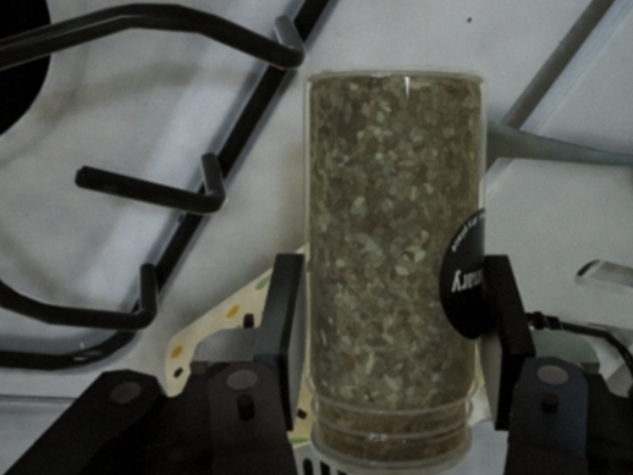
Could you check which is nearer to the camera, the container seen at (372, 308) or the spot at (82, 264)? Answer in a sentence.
That's the container seen at (372, 308).
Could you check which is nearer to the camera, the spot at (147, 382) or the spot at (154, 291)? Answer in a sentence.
That's the spot at (147, 382).
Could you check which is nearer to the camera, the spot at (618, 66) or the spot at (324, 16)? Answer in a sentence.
That's the spot at (324, 16).
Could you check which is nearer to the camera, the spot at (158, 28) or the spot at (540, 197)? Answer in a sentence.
That's the spot at (158, 28).
